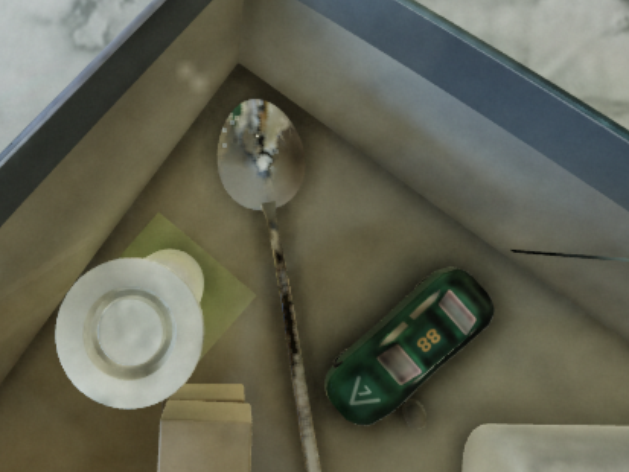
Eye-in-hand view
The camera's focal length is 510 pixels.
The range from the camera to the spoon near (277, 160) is 20 centimeters.
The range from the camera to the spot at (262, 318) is 21 centimeters.
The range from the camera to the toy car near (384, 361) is 20 centimeters.
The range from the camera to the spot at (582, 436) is 20 centimeters.
